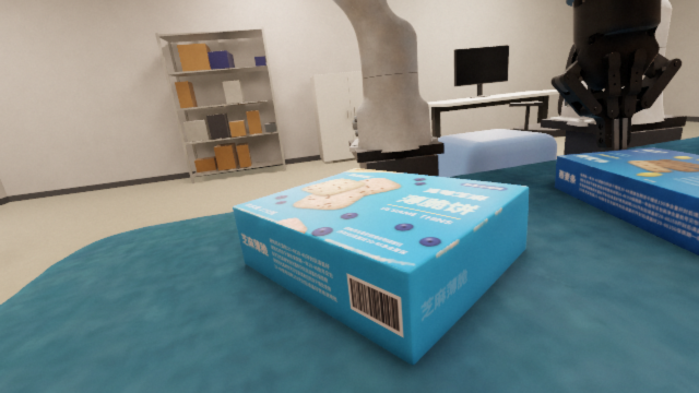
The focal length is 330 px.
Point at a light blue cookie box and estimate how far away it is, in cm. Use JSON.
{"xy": [395, 288], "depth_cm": 14.1}
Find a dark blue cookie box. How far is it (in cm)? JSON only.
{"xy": [646, 198], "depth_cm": 24.6}
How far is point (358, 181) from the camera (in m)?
0.281
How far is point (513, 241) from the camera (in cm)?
21.8
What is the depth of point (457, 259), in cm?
16.0
